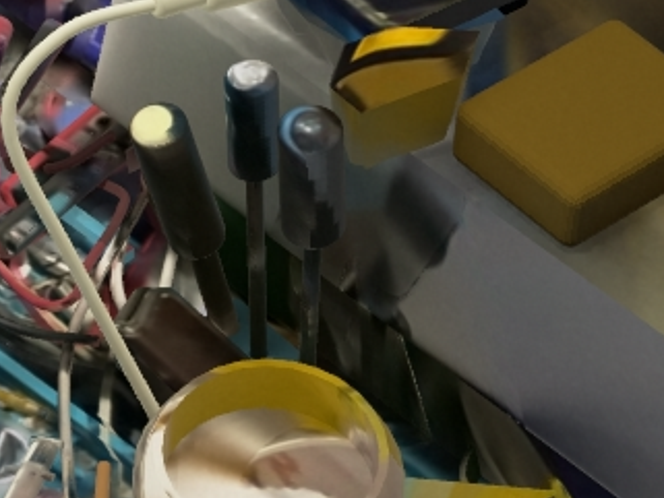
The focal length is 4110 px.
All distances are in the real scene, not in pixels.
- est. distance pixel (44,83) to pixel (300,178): 0.2 meters
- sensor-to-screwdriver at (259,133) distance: 1.3 meters
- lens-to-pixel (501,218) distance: 1.3 meters
